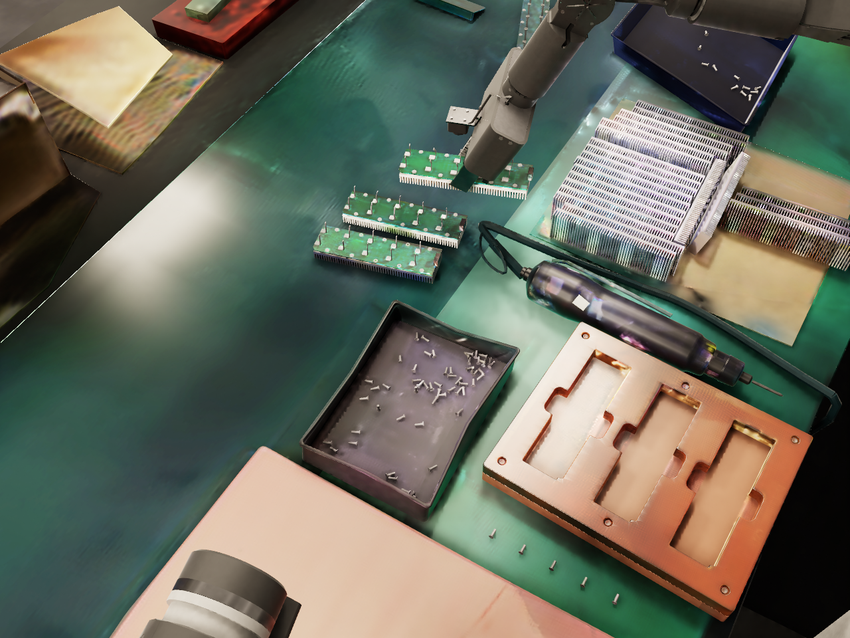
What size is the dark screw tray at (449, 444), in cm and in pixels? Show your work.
Physical span ~ 22.7 cm
Edges: (358, 489), (451, 325)
Span in pixels = sqrt((451 - 358)**2 + (489 - 325)**2) = 189 px
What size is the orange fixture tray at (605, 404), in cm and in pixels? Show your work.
Physical span ~ 28.3 cm
Edges: (533, 390), (770, 530)
Span in pixels = sqrt((770 - 533)**2 + (530 - 390)**2) = 275 px
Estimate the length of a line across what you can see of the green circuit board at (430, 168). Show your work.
Physical span ~ 4.8 cm
Edges: (428, 185), (433, 147)
Span in pixels = sqrt((433 - 428)**2 + (185 - 147)**2) = 38 px
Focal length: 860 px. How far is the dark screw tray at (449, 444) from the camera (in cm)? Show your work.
Distance = focal length * physical span / span in pixels = 860 * 22.7 / 189 = 103.3 cm
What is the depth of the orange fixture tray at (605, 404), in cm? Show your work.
Distance = focal length * physical span / span in pixels = 860 * 28.3 / 275 = 88.5 cm
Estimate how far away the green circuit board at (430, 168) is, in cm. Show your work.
Distance = focal length * physical span / span in pixels = 860 * 4.8 / 38 = 108.6 cm
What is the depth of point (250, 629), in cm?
42.6
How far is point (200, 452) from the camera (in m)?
0.98
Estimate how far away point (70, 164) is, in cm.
124.9
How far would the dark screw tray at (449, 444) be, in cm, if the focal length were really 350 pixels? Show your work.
Distance = focal length * physical span / span in pixels = 350 * 22.7 / 189 = 42.0 cm
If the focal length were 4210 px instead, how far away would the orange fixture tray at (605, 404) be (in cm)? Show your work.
Distance = focal length * physical span / span in pixels = 4210 * 28.3 / 275 = 433.2 cm
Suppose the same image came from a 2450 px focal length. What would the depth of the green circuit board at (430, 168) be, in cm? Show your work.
Distance = focal length * physical span / span in pixels = 2450 * 4.8 / 38 = 309.5 cm
